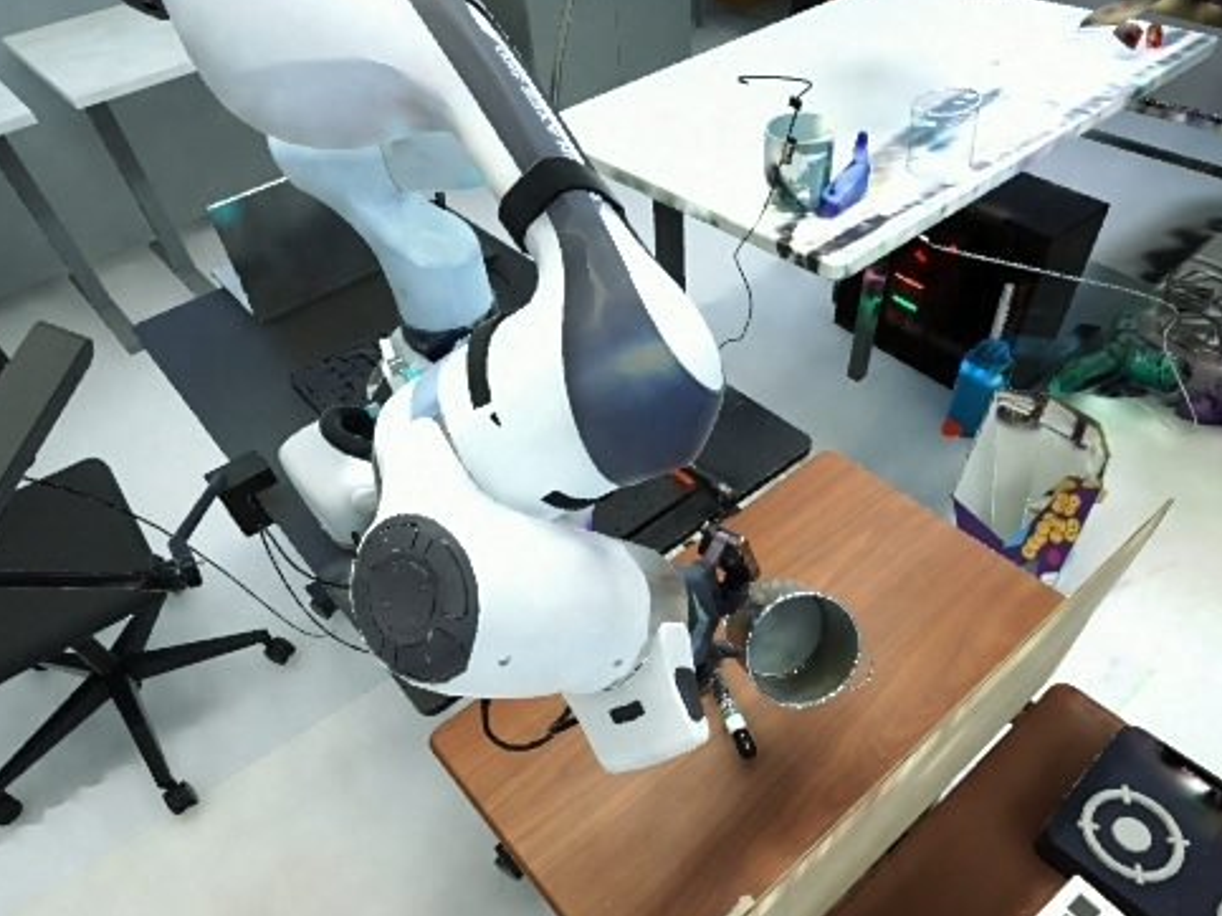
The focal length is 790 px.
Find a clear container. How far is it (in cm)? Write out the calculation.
Position in the image: (944, 163)
Opposite edges: (938, 184), (947, 86)
Size in pixels = √((947 − 938)² + (184 − 86)²) = 98 px
Physical size ≈ 16.3 cm
Distance from the camera = focal length × physical size ÷ size in pixels = 790 × 16.3 ÷ 98 = 131.4 cm
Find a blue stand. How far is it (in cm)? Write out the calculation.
Position in the image: (856, 180)
Opposite edges: (830, 214), (867, 153)
Size in pixels = √((867 − 830)² + (214 − 153)²) = 71 px
Physical size ≈ 11.4 cm
Distance from the camera = focal length × physical size ÷ size in pixels = 790 × 11.4 ÷ 71 = 126.8 cm
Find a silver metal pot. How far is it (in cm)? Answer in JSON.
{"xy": [823, 654], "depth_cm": 69.0}
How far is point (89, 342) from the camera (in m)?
0.594
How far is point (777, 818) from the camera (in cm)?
70.7
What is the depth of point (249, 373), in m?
1.228
